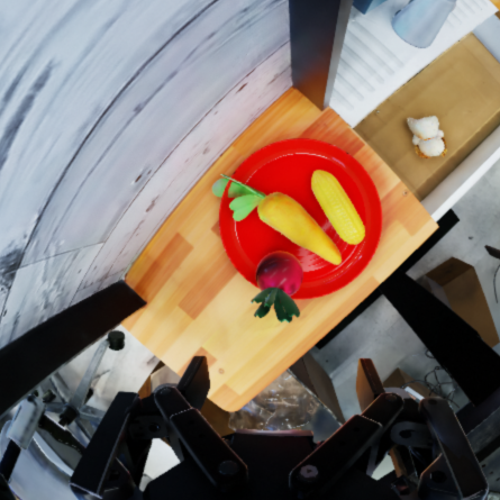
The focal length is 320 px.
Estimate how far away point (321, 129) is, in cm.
32.6
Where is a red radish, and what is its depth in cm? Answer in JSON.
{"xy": [276, 281], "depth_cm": 32.5}
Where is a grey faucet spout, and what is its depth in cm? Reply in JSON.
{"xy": [424, 27], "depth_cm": 16.2}
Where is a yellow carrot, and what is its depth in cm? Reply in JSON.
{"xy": [288, 217], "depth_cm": 31.7}
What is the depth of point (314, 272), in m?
0.376
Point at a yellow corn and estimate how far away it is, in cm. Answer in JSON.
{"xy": [353, 229], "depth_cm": 32.8}
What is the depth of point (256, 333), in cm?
40.5
